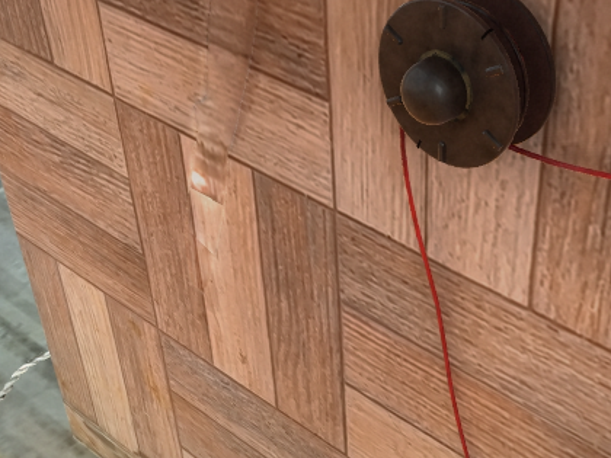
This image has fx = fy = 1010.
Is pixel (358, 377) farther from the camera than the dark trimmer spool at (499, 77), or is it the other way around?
pixel (358, 377)
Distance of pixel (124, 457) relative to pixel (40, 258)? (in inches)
6.3
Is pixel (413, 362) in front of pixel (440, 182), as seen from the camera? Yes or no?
no
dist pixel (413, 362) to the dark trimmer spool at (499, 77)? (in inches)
6.8
